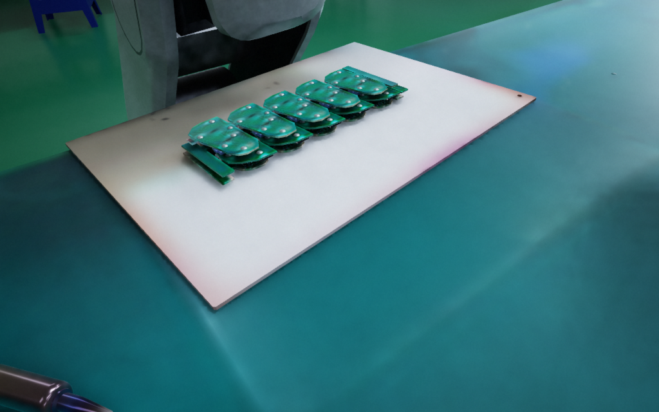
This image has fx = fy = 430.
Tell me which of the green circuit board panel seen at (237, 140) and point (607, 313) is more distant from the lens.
the green circuit board panel seen at (237, 140)
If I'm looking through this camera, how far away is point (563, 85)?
251 millimeters
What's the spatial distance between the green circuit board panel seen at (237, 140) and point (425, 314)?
110 millimeters
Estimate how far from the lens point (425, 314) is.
127 millimeters
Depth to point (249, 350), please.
119 millimeters
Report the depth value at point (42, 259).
149 millimeters
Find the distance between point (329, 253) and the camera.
148 millimeters
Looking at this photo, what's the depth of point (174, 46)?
467 millimeters
